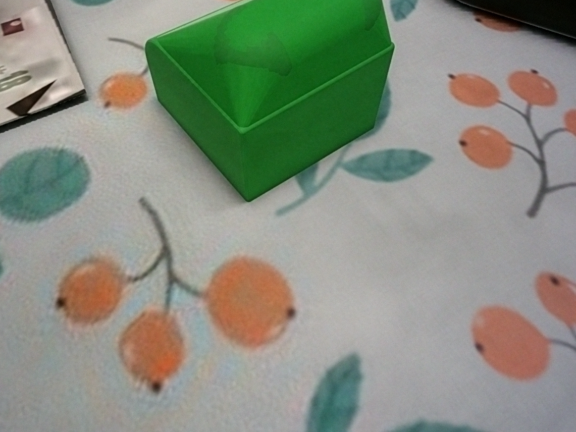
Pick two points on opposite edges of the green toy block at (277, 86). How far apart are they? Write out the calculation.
True size ≈ 8.3 cm
Endpoints: (181, 128), (390, 38)
Size in the image = √((390 - 181)² + (128 - 38)²) = 228 px
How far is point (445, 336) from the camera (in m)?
0.138
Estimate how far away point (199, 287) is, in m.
0.146
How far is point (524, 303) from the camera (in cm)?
14.3
